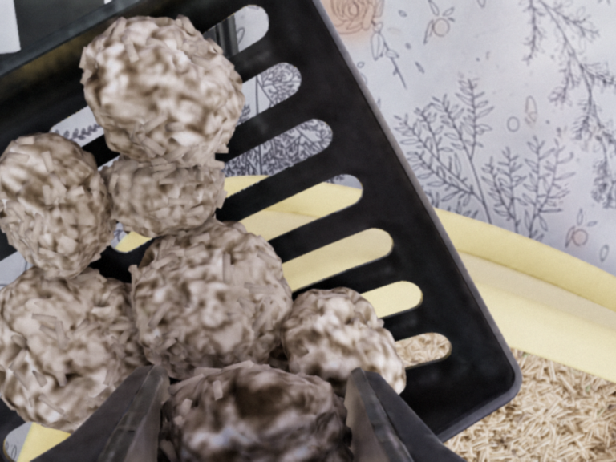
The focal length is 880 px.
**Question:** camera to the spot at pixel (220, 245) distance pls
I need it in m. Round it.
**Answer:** The spot at pixel (220, 245) sits about 0.16 m away.

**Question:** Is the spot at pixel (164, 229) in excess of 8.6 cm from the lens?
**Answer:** yes

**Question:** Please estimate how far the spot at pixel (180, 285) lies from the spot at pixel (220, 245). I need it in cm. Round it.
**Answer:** That's roughly 1 cm.

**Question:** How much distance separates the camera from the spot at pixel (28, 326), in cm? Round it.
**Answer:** It's about 16 cm away.

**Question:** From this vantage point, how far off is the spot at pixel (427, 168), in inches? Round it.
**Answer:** Roughly 16 in.

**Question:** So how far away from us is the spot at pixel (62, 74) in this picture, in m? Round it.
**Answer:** It's about 0.17 m away.

